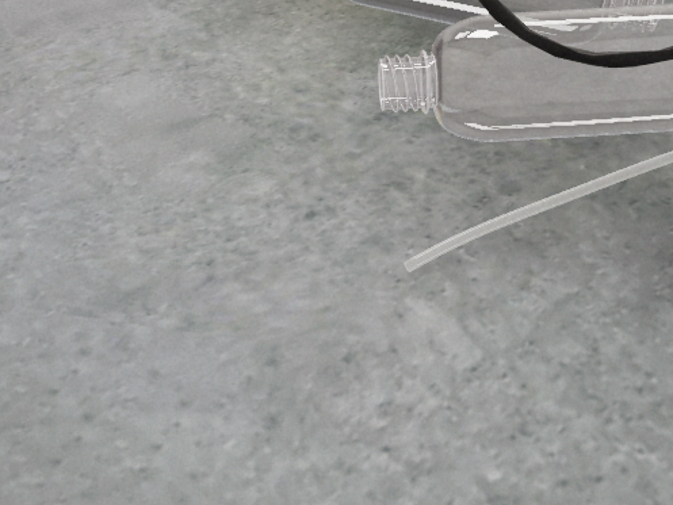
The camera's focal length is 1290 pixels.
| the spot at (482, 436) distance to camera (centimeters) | 29.7 |
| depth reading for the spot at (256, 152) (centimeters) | 39.0 |
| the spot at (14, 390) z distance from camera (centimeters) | 31.0 |
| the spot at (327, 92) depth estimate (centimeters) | 41.6 |
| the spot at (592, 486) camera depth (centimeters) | 28.5 |
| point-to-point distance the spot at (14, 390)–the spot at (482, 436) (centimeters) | 11.3 |
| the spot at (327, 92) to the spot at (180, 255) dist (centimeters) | 9.3 |
